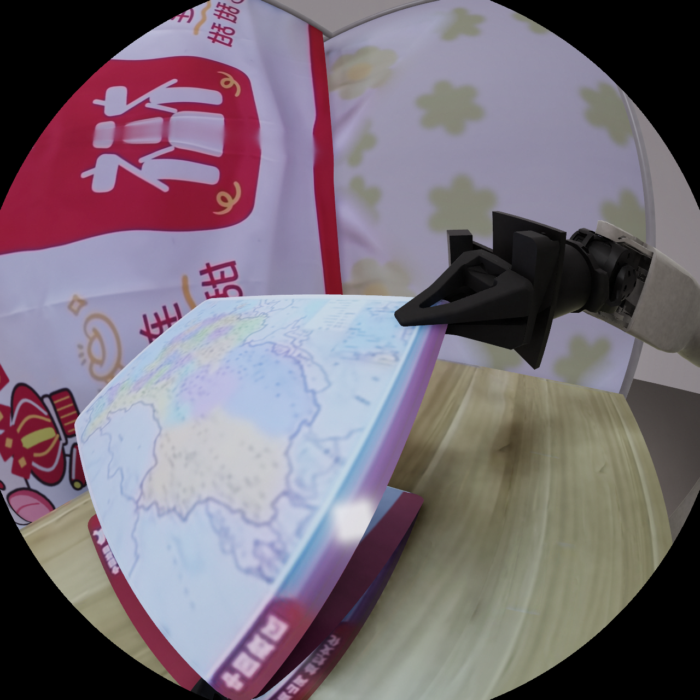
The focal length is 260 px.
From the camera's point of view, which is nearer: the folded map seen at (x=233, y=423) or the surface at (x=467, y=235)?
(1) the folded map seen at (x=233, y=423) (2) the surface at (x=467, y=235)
1
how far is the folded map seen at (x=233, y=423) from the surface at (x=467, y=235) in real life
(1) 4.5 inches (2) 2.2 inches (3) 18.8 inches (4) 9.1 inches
4
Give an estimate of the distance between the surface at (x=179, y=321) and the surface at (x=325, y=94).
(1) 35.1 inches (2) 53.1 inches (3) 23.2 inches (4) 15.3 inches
3
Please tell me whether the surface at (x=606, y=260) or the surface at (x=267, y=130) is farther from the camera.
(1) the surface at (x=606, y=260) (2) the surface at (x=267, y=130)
2
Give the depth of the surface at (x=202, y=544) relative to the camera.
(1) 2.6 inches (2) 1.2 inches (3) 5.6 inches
1
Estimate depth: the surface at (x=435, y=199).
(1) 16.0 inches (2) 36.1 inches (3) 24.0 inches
1
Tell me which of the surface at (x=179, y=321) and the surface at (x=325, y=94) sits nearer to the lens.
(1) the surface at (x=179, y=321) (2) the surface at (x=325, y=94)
1
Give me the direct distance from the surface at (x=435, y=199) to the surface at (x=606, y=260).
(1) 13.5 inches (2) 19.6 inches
1
